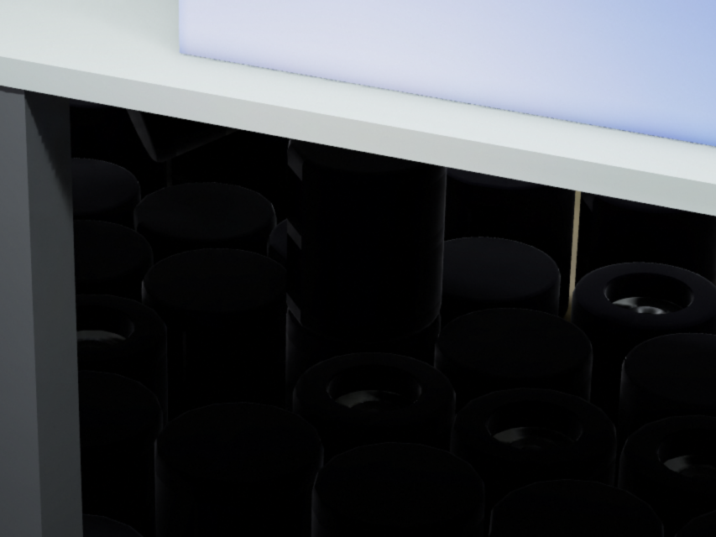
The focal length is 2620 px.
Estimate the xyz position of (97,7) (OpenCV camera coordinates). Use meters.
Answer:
(-0.103, -0.104, 1.041)

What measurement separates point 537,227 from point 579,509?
0.317m

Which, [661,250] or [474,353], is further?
[661,250]

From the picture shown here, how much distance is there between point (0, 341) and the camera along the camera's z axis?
105.4 cm

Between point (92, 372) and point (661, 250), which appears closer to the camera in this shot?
point (92, 372)

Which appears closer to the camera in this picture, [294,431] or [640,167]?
[640,167]

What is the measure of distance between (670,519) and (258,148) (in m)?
0.452

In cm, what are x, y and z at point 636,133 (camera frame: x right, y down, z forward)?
(10.0, -4.8, 94.1)

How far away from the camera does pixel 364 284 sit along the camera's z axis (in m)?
1.441

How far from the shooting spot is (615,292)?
1543 millimetres

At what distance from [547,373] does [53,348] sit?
1.422 feet

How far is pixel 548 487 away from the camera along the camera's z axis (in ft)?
4.358

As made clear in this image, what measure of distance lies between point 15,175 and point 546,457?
0.430m

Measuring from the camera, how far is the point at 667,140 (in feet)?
3.072

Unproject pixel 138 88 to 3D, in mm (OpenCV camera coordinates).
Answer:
(-82, -67, 976)

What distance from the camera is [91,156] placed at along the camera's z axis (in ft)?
5.538

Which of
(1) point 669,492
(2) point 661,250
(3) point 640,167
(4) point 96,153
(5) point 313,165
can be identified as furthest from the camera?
(4) point 96,153

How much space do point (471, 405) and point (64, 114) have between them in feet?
1.407

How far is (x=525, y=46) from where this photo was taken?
0.943m

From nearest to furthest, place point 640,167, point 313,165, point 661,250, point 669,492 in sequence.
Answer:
point 640,167 → point 669,492 → point 313,165 → point 661,250

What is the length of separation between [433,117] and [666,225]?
62.4 cm

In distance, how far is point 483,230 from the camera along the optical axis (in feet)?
5.242

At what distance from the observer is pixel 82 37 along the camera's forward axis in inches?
39.86
